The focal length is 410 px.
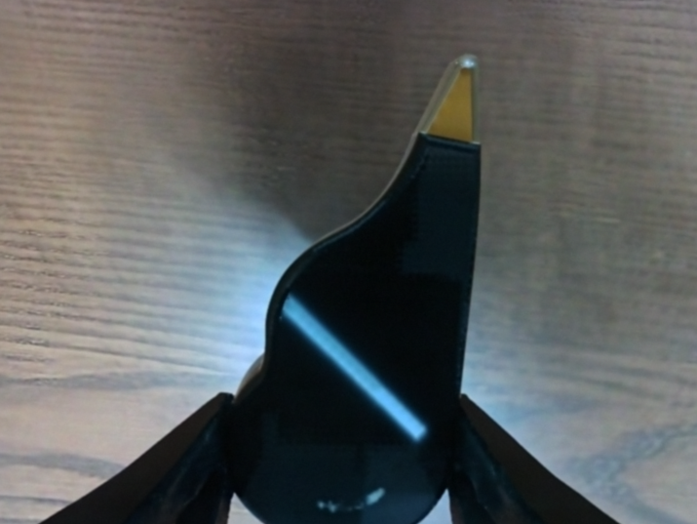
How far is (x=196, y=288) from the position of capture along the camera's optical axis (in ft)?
0.555

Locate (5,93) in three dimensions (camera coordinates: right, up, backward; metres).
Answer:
(-0.130, 0.064, -0.152)

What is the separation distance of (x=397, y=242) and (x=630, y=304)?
144 mm

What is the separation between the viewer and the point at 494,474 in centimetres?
6.1

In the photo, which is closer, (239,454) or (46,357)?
(239,454)

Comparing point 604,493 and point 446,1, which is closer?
point 446,1

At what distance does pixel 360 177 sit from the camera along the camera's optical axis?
15.6 centimetres

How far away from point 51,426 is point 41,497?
4.2 cm

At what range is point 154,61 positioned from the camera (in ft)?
0.484

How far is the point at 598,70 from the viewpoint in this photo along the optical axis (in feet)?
0.473

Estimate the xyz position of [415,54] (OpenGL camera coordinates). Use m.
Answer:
(0.024, 0.074, -0.144)

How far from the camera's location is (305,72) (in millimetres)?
147

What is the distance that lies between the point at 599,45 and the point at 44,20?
0.649 ft

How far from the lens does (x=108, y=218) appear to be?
6.40 inches

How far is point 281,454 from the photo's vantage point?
82 mm

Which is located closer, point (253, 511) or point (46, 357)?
point (253, 511)

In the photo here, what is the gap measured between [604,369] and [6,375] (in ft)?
0.865
